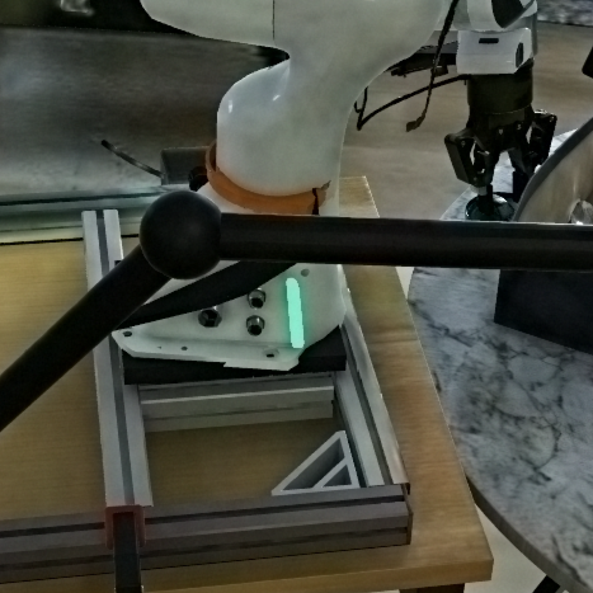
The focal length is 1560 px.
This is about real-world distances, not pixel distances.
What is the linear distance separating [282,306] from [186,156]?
0.370m

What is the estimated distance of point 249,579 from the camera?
4.215 ft

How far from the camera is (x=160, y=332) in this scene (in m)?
1.428

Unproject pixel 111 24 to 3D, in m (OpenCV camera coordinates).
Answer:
(-0.370, -0.541, 3.170)

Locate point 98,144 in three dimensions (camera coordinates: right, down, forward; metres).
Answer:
(-0.423, -0.324, 3.376)

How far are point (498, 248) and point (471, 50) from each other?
31.87 inches

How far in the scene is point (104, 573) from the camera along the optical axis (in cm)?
128.6

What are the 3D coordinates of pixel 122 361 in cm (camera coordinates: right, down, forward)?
(-16.0, 6.0, 143.8)

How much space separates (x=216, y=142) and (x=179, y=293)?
0.148m

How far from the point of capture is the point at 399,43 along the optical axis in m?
1.260

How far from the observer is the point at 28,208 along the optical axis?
1651mm

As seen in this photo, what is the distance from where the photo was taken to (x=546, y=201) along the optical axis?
1.730 meters

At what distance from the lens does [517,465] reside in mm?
1479

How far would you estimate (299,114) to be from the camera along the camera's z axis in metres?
1.305

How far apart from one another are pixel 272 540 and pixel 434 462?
0.186m

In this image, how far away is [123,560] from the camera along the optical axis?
1208 millimetres
